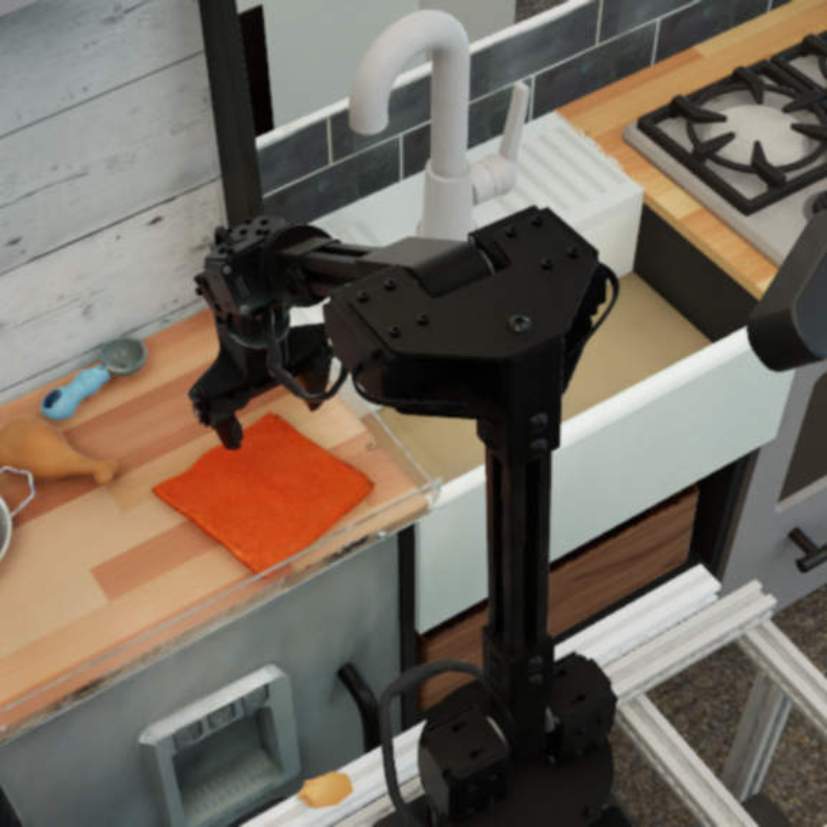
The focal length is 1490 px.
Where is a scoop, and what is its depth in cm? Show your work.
Pixel: (115, 359)
Opposite edges: (41, 410), (143, 343)
Size in pixels = sqrt((143 - 41)^2 + (410 - 343)^2) = 122 px
Actual size: about 9.1 cm
Depth = focal length * actual size / size in pixels = 1490 * 9.1 / 122 = 111.1 cm
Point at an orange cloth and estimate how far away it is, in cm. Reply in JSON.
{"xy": [310, 493], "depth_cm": 101.3}
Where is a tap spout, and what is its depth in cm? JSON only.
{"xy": [454, 118], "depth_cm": 106.6}
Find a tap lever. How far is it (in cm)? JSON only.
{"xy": [504, 173], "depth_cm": 113.6}
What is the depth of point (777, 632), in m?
0.945
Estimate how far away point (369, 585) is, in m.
1.073
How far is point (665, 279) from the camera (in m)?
1.218
